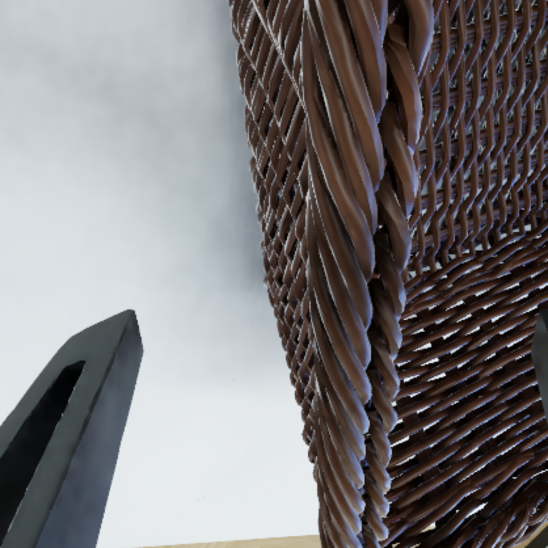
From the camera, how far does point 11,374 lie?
243 mm

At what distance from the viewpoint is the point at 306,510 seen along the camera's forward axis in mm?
399

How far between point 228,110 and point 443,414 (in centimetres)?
12.9

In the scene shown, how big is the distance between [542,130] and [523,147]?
1.0 centimetres

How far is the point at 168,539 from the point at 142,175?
0.210m

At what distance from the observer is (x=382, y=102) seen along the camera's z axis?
3.61 inches

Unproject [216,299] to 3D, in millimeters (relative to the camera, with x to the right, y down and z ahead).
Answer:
(-19, 8, 259)

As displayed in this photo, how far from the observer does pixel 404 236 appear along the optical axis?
10.9cm

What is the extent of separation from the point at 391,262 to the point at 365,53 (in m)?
0.040

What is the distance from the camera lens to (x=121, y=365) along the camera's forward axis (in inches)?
4.02

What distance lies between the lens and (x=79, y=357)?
0.099m

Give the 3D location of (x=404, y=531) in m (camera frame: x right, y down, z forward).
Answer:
(0.042, 0.080, 0.234)

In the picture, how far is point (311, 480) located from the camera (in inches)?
14.91

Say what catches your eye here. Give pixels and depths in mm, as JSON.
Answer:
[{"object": "dark brown basket", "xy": [319, 3], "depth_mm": 82}]

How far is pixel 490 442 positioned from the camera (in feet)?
0.824
